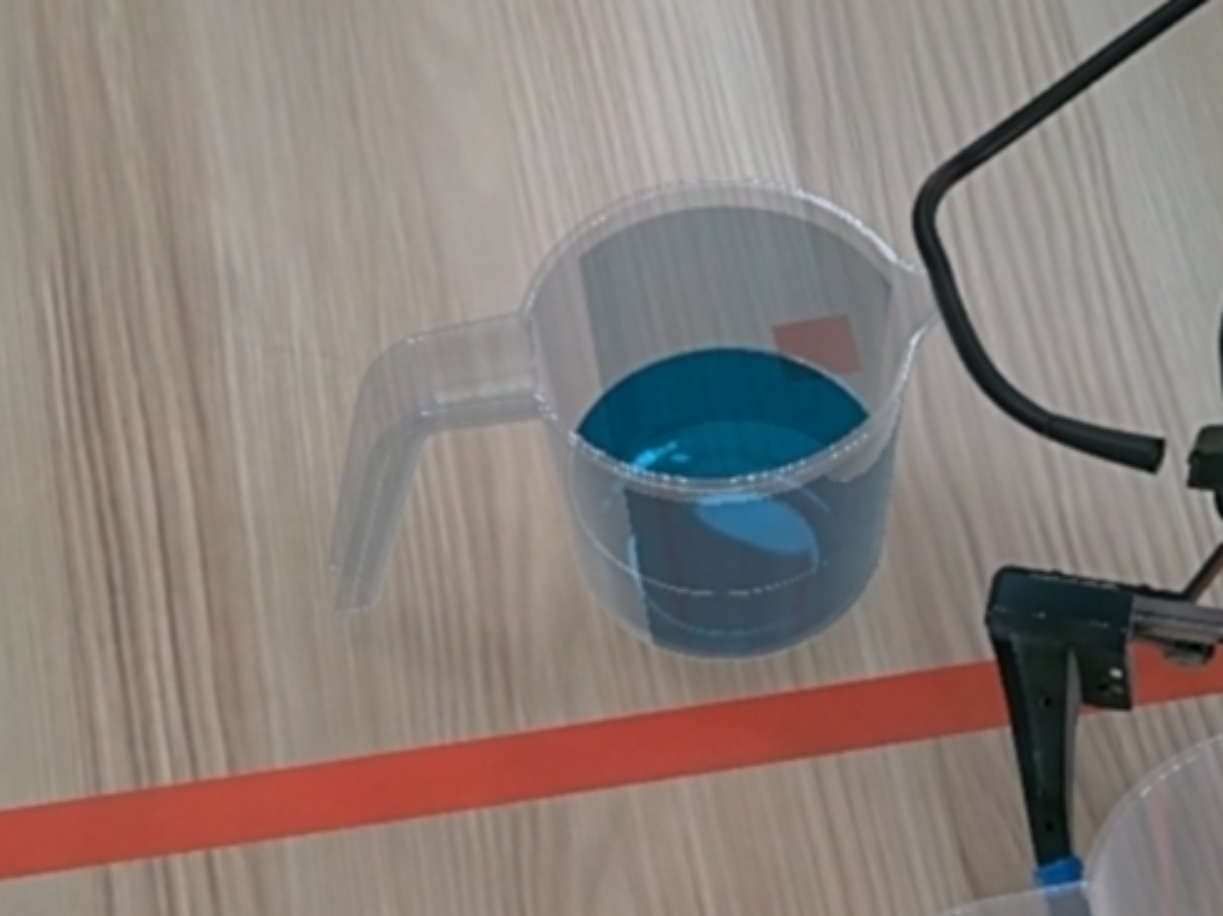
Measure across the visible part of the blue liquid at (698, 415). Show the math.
Actual size ≈ 12.6 cm
Edges: (362, 377), (898, 438)
Size in pixels = √((898 − 362)² + (438 − 377)²) = 539 px
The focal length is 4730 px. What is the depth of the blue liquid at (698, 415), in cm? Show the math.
Distance from the camera = focal length × actual size ÷ size in pixels = 4730 × 12.6 ÷ 539 = 110.6 cm
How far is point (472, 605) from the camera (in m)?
1.155
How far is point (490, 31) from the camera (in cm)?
127.6
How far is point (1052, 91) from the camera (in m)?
1.084
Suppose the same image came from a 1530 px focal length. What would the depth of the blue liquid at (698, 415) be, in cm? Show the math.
Distance from the camera = focal length × actual size ÷ size in pixels = 1530 × 12.6 ÷ 539 = 35.8 cm
